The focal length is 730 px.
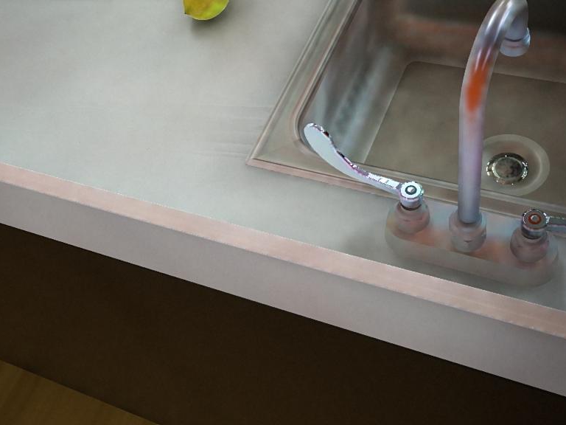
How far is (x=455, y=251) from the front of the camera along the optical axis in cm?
63.9

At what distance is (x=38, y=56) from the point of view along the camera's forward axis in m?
0.929

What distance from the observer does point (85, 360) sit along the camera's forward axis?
1268mm

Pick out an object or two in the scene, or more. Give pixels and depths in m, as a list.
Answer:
- faucet handle (406, 192): 0.629 m
- faucet spout (499, 20): 0.478 m

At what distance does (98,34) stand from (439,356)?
0.598 meters

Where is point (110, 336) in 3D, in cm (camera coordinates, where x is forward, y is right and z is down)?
(103.6, -24.7, 17.8)

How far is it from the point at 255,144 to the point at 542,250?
314 mm

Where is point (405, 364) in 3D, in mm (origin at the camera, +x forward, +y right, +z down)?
(658, 110, 137)

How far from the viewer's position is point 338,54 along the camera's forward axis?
851 mm

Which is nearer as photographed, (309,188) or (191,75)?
(309,188)

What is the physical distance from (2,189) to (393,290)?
39.3 cm

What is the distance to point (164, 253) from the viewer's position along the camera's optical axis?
667 mm

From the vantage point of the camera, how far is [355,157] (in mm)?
883

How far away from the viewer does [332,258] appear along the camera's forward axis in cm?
56.6

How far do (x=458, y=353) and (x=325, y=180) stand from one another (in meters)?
0.226

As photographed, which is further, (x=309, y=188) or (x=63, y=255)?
(x=63, y=255)

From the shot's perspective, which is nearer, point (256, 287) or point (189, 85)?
point (256, 287)

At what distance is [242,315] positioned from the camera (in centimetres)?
72.4
